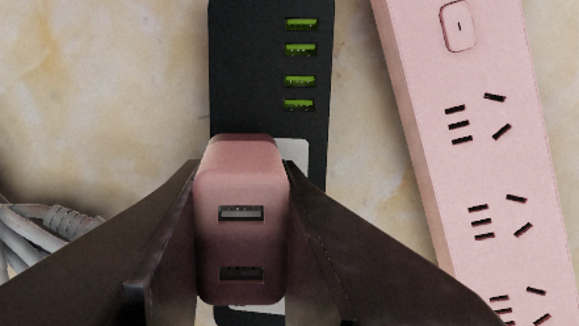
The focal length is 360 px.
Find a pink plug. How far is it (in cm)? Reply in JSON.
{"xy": [247, 239], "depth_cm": 9.6}
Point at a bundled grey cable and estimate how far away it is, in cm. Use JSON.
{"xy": [16, 239], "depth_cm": 17.8}
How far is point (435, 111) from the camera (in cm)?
13.8
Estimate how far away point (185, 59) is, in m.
0.177
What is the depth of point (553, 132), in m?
0.160
